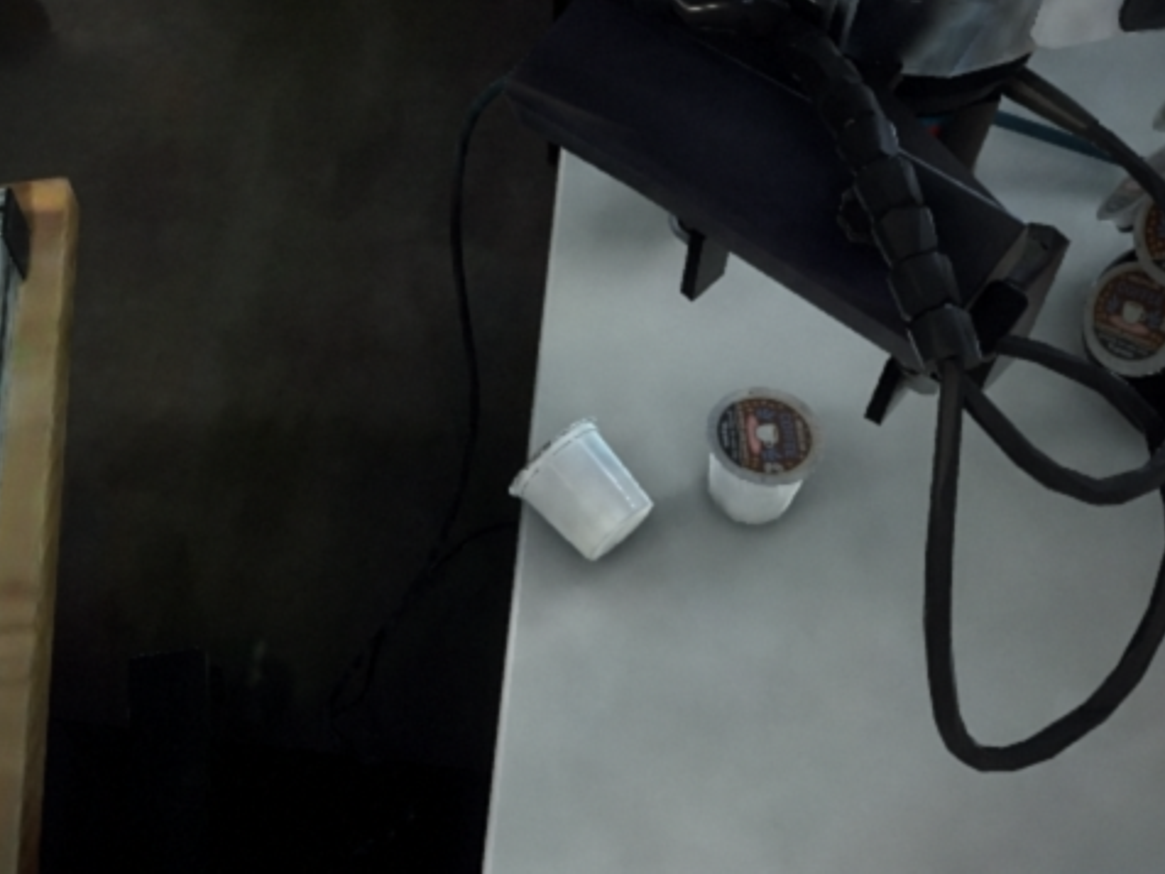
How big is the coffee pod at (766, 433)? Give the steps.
Real size ≈ 5.9 cm
Opposite edges: (766, 387), (766, 520)
Size in pixels = 520 − 387 = 133 px
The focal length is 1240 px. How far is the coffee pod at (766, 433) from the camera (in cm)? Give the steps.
Depth = focal length × real size / size in pixels = 1240 × 5.9 / 133 = 55.0 cm
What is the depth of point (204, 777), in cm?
127.2
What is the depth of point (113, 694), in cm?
143.6
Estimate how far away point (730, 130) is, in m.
0.312
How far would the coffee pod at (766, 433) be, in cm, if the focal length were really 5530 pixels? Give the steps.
Depth = focal length × real size / size in pixels = 5530 × 5.9 / 133 = 245.3 cm
